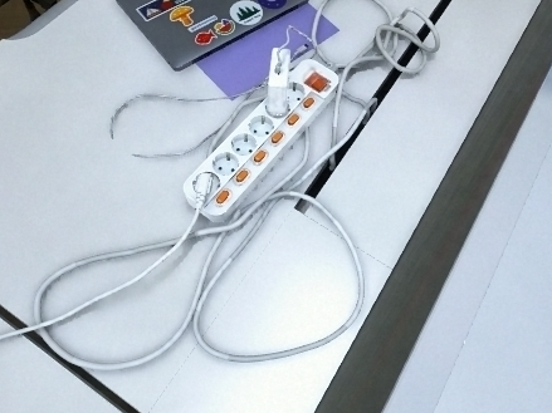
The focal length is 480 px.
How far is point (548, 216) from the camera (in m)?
0.76
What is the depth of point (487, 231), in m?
0.30
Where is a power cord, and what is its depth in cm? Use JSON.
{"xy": [58, 350], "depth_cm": 60.5}
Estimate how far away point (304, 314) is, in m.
0.66
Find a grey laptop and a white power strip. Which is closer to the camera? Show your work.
Grey laptop: at (237, 3), depth ≈ 89.5 cm
White power strip: at (316, 83), depth ≈ 78.5 cm
Compare the depths: 78.5 < 89.5
Closer to the camera: white power strip
